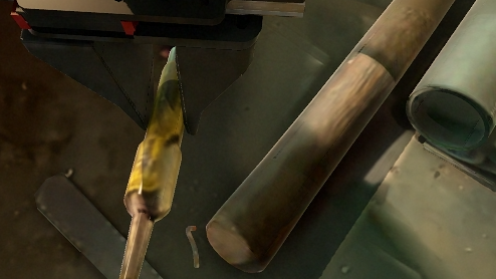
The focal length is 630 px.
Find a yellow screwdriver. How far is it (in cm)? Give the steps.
Pixel: (154, 198)
Edge pixels: (131, 171), (176, 182)
Apparent size = √((176 − 131)² + (182 − 171)²) = 46 px
Real size ≈ 1.6 cm
Depth = focal length × real size ÷ apparent size = 630 × 1.6 ÷ 46 = 21.9 cm
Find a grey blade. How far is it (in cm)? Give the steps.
Pixel: (51, 201)
Edge pixels: (73, 244), (103, 215)
Apparent size = √((103 − 73)² + (244 − 215)²) = 42 px
Real size ≈ 2.2 cm
Depth = focal length × real size ÷ apparent size = 630 × 2.2 ÷ 42 = 33.0 cm
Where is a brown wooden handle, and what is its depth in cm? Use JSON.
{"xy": [306, 152], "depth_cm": 33.0}
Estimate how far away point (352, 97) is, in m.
0.350
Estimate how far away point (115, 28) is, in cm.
15.7
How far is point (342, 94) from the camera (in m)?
0.350
